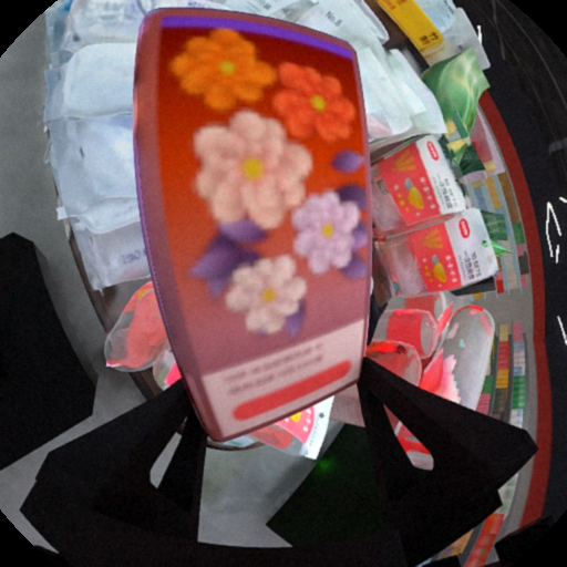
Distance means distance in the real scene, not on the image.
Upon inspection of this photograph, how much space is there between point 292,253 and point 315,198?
1.7 cm

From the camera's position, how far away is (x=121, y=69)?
4.36 inches

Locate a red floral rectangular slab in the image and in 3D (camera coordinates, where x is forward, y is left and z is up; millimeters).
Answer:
(234, 298), at (64, 13, -4)

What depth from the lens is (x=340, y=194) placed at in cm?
7.0

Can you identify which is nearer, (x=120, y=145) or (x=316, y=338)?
(x=316, y=338)

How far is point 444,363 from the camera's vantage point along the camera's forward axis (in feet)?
1.154

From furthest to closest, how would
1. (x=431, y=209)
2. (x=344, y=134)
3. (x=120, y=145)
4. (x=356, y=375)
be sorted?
(x=431, y=209) > (x=120, y=145) > (x=356, y=375) > (x=344, y=134)

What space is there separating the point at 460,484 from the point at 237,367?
68 mm

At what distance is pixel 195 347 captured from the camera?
63mm

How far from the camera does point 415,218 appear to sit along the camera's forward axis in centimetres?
40.7

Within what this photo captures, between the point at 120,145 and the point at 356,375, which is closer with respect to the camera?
the point at 356,375

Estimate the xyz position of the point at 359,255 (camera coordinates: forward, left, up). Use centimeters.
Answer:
(8.0, -2.5, 0.9)

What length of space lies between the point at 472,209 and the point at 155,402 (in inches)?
20.23

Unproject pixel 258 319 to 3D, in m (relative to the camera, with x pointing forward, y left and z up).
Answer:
(0.069, 0.007, -0.010)

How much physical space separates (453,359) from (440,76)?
0.511 metres

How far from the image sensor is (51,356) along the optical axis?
18.55 inches

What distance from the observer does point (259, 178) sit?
58 mm

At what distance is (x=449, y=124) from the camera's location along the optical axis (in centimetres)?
32.5
